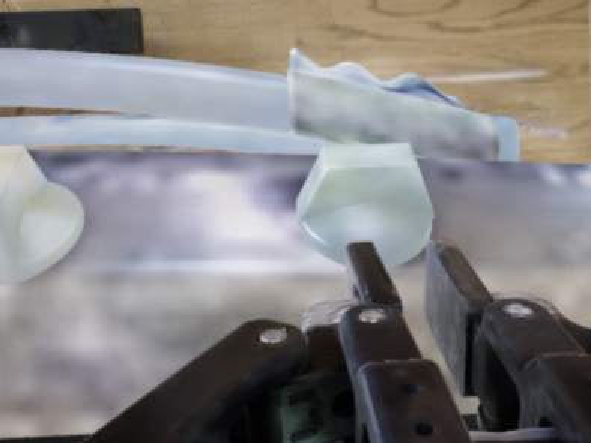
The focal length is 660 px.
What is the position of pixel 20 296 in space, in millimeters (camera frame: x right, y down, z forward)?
(-91, 25, 218)

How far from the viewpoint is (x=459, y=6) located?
1.152m

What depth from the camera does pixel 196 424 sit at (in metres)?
0.093

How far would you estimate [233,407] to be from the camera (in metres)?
0.100

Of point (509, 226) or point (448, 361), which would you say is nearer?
point (448, 361)

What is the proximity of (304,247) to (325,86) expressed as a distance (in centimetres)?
10.0

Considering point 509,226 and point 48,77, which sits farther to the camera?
point 48,77

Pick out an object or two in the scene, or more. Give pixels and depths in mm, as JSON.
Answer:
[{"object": "stove knob", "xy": [378, 186], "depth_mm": 226}, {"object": "oven door handle", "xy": [106, 78], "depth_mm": 296}]

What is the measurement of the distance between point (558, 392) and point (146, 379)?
0.158 m

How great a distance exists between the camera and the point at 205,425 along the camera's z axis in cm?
9.4

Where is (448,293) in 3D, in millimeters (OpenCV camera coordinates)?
(33, 15, 143)

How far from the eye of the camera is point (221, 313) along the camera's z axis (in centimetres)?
22.1

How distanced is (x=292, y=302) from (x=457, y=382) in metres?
0.090

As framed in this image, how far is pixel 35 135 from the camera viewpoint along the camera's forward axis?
0.579 m

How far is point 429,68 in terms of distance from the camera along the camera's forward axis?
1156 millimetres

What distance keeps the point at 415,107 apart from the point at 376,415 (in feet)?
0.769

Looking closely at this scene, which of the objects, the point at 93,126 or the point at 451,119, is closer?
the point at 451,119

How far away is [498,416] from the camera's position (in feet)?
0.409
